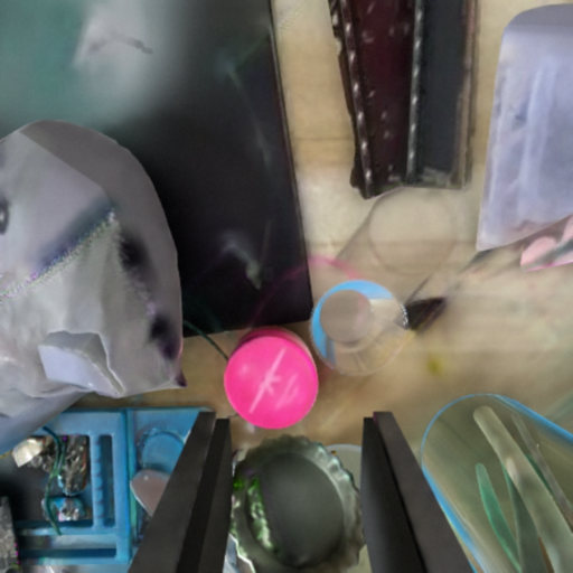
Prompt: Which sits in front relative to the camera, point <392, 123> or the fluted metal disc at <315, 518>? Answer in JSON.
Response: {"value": "fluted metal disc at <315, 518>"}

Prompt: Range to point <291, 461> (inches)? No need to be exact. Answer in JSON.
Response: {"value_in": 4}

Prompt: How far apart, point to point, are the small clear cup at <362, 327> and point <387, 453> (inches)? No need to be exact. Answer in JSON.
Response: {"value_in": 6}

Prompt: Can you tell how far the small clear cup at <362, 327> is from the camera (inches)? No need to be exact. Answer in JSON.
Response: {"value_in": 9}

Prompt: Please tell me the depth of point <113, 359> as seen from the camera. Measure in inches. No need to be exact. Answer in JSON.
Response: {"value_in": 6}

